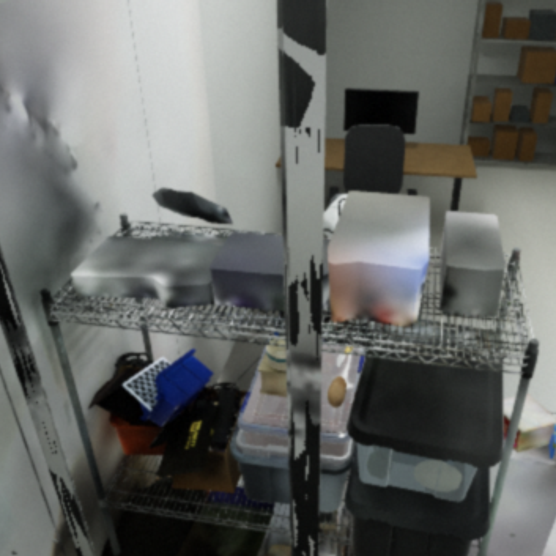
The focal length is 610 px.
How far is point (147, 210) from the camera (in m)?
2.47
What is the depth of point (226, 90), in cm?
336.9
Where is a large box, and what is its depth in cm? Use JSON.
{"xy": [391, 262], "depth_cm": 154.6}
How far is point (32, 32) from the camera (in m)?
1.63
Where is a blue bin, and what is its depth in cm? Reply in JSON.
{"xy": [181, 388], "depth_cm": 212.3}
